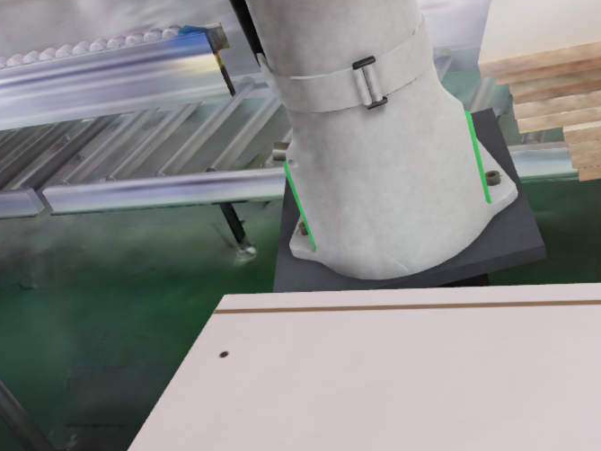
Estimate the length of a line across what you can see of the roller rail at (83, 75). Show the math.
Physical size: about 13.4 cm
Endpoints: (77, 45), (92, 117)
Size in pixels = sqrt((92 - 77)^2 + (117 - 45)^2) = 74 px
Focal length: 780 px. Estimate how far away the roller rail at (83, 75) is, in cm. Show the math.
Distance = focal length * physical size / size in pixels = 780 * 13.4 / 74 = 141.2 cm
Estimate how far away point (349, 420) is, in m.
0.417
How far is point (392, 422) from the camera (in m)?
0.409
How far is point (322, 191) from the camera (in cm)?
56.4
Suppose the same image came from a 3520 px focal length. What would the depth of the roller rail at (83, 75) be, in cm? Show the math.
Distance = focal length * physical size / size in pixels = 3520 * 13.4 / 74 = 637.4 cm
